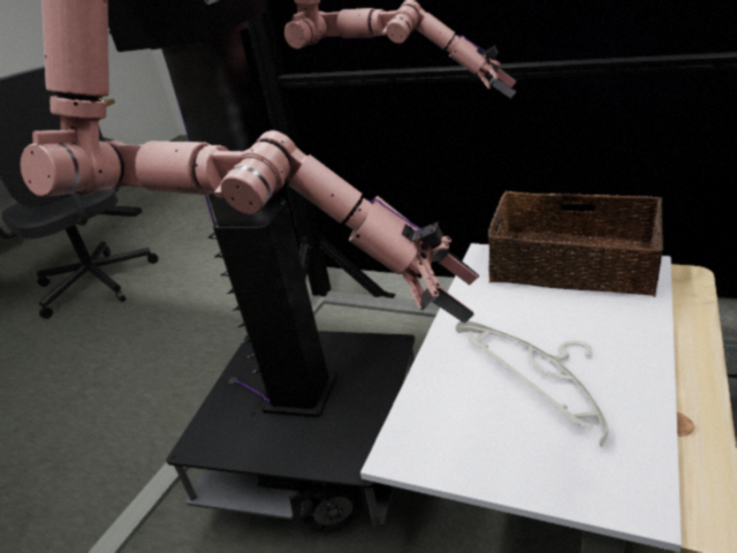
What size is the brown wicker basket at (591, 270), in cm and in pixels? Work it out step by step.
Actual span ~ 37.9 cm
Edge pixels: (488, 236), (663, 247)
Span in the image = sqrt((663 - 488)**2 + (247 - 236)**2) = 175 px
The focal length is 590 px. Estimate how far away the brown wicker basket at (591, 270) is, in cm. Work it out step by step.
Depth = focal length * actual span / span in the image = 590 * 37.9 / 175 = 127.8 cm
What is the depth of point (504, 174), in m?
2.328
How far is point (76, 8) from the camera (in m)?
0.694
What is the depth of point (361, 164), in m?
2.487
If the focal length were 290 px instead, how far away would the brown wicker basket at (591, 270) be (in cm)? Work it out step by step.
Depth = focal length * actual span / span in the image = 290 * 37.9 / 175 = 62.8 cm
